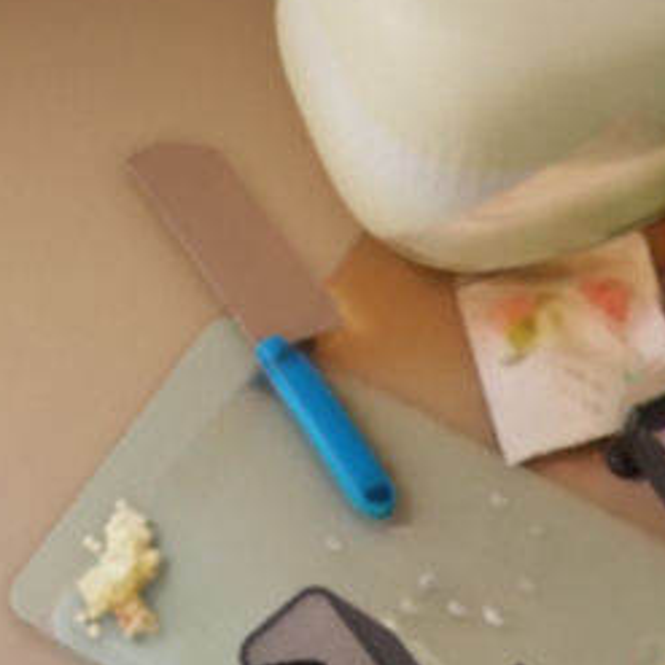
**Question:** Could you tell me how far apart the cream appliance seen at (469, 30) and the surface at (211, 354) really are, in feet?
**Answer:** about 0.8 ft

**Question:** What's the distance to the cream appliance seen at (469, 30) from the camera position, in feet?
**Answer:** about 4.5 ft

**Question:** Give the depth of the surface at (36, 609) relative to the camera. Measure in feet.
**Answer:** about 4.5 ft

**Question:** Is the separation between the surface at (604, 294) and the camera under 10 ft? Return a boolean.
**Answer:** true

**Question:** I want to know how far the surface at (499, 389) is from the camera. Measure in feet.
**Answer:** about 4.8 ft

